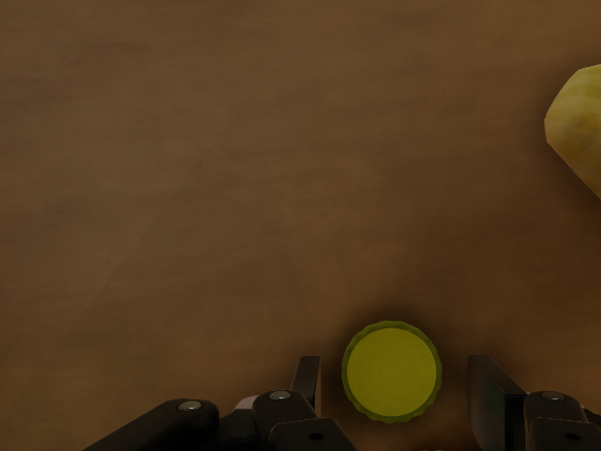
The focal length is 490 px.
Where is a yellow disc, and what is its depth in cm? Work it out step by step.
Location: (392, 365)
Edge pixels: (391, 320), (391, 423)
Size in pixels = 423 - 320 = 103 px
Actual size ≈ 3.2 cm
Depth = focal length · actual size / size in pixels = 490 · 3.2 / 103 = 15.2 cm
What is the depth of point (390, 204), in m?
0.157
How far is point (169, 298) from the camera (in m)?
0.161
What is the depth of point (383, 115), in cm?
15.6
